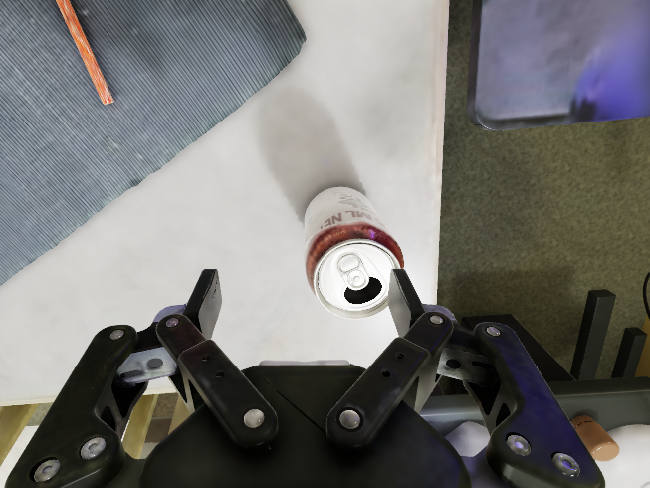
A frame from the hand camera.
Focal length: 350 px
Depth check: is the point at (x=48, y=301) in front of the point at (x=438, y=40) from the camera's point of view?
no
Range to the orange straw at (x=100, y=80)? (in cm) No need to be exact. Answer in a sentence.
It's roughly 26cm from the lens.
Give the depth of the point at (x=52, y=436) relative to the camera. (in cm) No need to be exact. Tell me briefly.
About 9cm.
Guess how far the point at (x=635, y=276) is from the lens. (in cm) No need to be exact. Tell me briefly.
Depth: 126cm.
what is distance of the point at (x=611, y=54) to the camera
(in cm) No need to be exact. Tell me briefly.
31cm.
How far is it from the point at (x=52, y=436) over to the orange straw at (x=100, y=80)? (in cm) No need to be exact. Answer in a sentence.
My estimate is 27cm.
Distance of the point at (x=435, y=265) from camera < 20cm?
no
